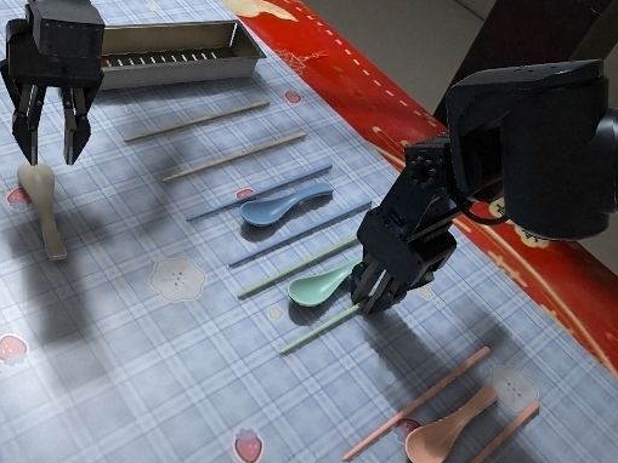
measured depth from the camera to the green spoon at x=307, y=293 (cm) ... 68.7
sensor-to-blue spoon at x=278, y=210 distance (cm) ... 75.4
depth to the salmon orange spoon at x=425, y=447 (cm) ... 60.8
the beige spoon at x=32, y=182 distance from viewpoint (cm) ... 65.5
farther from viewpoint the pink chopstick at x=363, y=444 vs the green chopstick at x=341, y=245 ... green chopstick
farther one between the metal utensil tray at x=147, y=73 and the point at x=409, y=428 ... metal utensil tray at x=147, y=73
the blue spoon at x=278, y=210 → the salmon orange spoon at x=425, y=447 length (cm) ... 31.4
